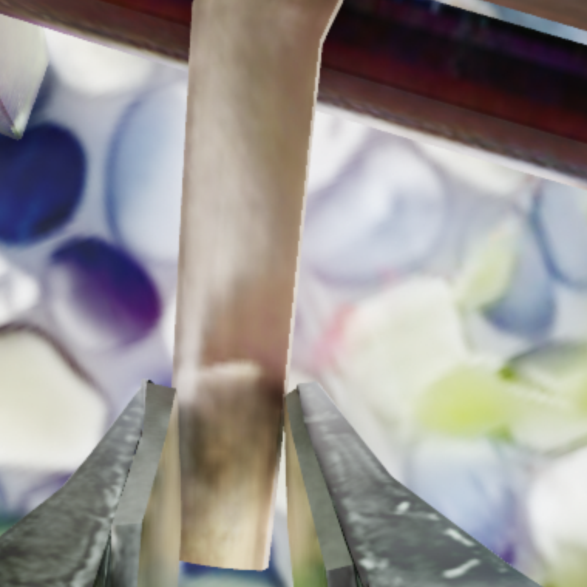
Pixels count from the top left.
Which has the larger depth value, the bent firewood strip at pixel (x=252, y=119) or point (x=538, y=444)? Tell me briefly. -> It would be point (x=538, y=444).
Which has the larger depth value, point (x=351, y=277) or point (x=542, y=170)? Tell me briefly. -> It would be point (x=351, y=277).
Which has the larger depth value, point (x=244, y=14) or point (x=110, y=67)? Tell me briefly. -> It would be point (x=110, y=67).
Which has the larger depth value, point (x=473, y=405) or point (x=363, y=461)? Tell me briefly. -> It would be point (x=473, y=405).
Distance from the bent firewood strip at pixel (x=252, y=119) to point (x=542, y=170), in inches? Tell me briefly. -> roughly 3.0 inches
How far is point (x=538, y=444) to point (x=363, y=461), in inches? Tell me briefly. -> ~9.5 inches
